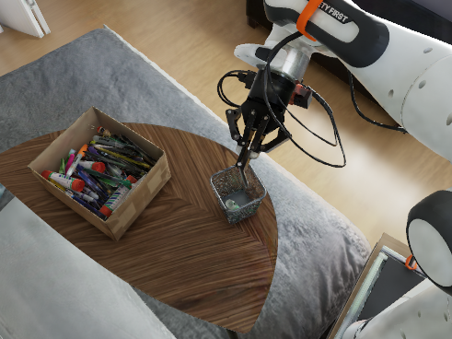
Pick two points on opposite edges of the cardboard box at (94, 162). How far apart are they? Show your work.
Physical size ~ 25.8 cm
Opposite edges: (59, 135), (148, 203)
Size in the image = sqrt((148 - 59)**2 + (203 - 135)**2) = 112 px
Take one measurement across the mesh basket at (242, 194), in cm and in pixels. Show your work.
Physical size ~ 10.1 cm
Opposite edges: (218, 201), (260, 181)
Size in the image = sqrt((260 - 218)**2 + (201 - 181)**2) = 47 px
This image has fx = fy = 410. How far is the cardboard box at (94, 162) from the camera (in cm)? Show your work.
Depth = focal length * physical size / size in the image = 410 * 25.8 / 112 = 94.4 cm
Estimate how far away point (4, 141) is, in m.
1.632
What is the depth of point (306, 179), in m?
2.068
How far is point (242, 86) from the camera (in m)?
2.406
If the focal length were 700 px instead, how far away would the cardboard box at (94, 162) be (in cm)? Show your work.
Depth = focal length * physical size / size in the image = 700 * 25.8 / 112 = 161.2 cm
